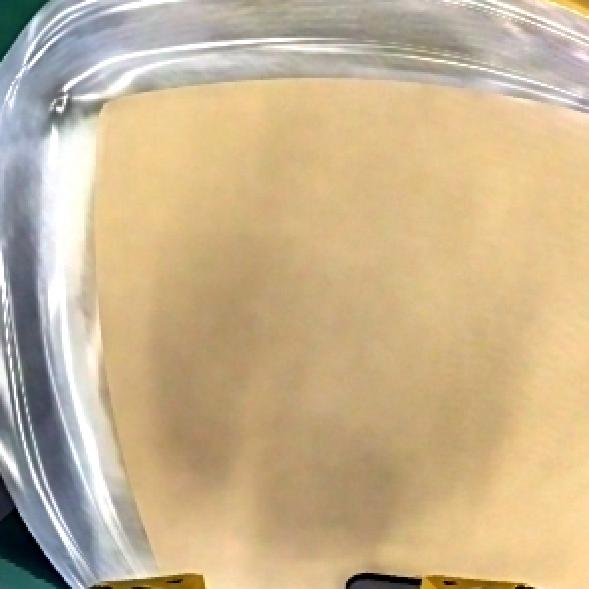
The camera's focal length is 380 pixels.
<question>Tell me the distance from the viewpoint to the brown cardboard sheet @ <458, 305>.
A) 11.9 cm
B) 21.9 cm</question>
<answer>A</answer>
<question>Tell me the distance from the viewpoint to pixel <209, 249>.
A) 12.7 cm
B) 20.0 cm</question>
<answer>A</answer>
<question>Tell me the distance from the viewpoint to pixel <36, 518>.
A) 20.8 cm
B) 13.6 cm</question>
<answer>B</answer>
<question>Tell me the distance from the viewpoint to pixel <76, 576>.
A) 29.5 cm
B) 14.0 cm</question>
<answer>B</answer>
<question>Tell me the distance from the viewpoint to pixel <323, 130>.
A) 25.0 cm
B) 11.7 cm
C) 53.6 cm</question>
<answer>B</answer>
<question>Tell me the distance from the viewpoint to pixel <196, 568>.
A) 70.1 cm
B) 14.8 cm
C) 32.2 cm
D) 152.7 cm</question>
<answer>B</answer>
